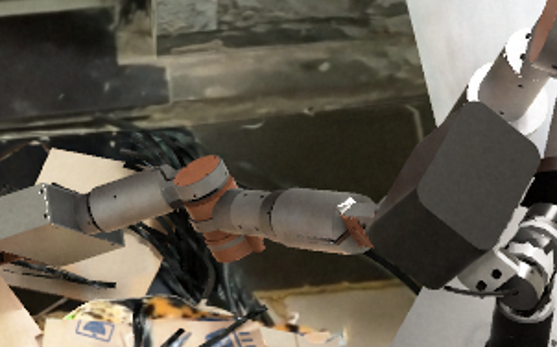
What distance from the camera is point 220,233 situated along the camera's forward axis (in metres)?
3.26

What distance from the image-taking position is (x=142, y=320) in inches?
128.48

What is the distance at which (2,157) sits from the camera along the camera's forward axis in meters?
3.58

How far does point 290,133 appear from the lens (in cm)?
362.3

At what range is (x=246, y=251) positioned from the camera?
3.27 meters

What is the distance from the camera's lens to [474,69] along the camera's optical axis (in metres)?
3.23

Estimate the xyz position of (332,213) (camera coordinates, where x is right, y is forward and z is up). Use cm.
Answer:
(5.2, 307.8, -3.8)

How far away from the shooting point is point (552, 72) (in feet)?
8.95

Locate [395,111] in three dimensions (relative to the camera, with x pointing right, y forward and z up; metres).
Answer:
(0.131, 3.646, 0.069)

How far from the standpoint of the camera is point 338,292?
136.69 inches

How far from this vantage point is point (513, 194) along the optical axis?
226.8cm

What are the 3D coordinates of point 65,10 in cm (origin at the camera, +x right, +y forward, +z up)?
(-24.3, 371.1, 18.6)
